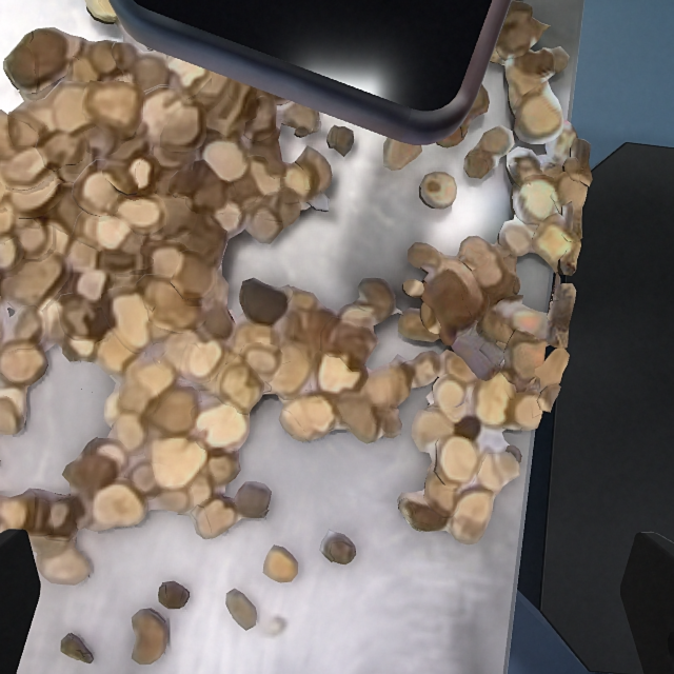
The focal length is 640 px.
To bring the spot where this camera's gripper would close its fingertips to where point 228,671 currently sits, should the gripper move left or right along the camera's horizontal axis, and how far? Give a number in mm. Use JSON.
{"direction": "left", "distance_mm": 35}

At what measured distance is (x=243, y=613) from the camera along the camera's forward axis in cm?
20.5

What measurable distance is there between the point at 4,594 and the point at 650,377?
0.758 metres

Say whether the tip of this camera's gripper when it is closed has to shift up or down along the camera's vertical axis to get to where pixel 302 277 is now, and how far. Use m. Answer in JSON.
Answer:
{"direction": "up", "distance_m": 0.057}

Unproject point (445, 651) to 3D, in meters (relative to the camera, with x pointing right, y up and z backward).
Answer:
(0.036, -0.104, -0.211)

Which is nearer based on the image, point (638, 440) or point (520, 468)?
point (520, 468)

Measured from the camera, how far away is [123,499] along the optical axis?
0.204m

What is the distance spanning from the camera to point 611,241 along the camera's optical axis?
0.742m

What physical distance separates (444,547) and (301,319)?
90 mm

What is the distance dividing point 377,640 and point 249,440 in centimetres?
7.8

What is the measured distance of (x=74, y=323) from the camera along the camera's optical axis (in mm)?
206

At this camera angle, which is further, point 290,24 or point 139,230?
point 139,230

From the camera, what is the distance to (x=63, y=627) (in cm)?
20.5

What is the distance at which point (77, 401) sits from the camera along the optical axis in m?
0.210

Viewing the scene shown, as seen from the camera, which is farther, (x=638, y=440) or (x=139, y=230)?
(x=638, y=440)

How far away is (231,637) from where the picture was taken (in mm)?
208

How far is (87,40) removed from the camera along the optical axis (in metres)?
0.214

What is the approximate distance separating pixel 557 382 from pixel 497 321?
29 mm

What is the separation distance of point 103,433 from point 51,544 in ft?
0.125

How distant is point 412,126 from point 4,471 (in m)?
0.169

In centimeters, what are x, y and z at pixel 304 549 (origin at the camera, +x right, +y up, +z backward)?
(-1.1, -7.0, -21.1)

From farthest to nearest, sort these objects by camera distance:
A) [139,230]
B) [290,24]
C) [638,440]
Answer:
1. [638,440]
2. [139,230]
3. [290,24]

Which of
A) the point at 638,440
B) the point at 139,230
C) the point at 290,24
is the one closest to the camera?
the point at 290,24

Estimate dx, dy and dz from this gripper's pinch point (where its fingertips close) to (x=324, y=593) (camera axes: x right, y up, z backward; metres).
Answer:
(-0.003, -0.047, -0.104)

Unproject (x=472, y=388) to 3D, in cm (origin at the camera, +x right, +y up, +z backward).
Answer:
(4.5, -1.7, -21.4)

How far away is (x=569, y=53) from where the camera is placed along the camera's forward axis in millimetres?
227

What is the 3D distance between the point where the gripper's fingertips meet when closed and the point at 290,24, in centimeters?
10.3
